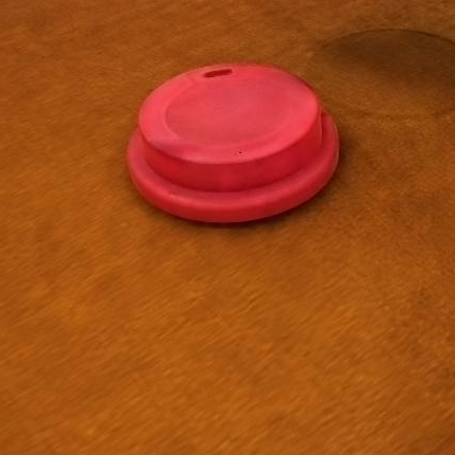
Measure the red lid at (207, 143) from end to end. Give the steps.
Real span ≈ 9.5 cm
Edge pixels: (129, 143), (338, 143)
Apparent span = 338 − 129 = 209 px
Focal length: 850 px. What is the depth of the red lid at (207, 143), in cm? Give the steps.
Depth = focal length × real span ÷ apparent span = 850 × 9.5 ÷ 209 = 38.6 cm
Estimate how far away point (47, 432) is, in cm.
29.5
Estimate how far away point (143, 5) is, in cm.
52.5
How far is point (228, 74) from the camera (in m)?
0.40
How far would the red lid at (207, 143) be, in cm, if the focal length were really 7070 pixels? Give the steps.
Depth = focal length × real span ÷ apparent span = 7070 × 9.5 ÷ 209 = 321.4 cm
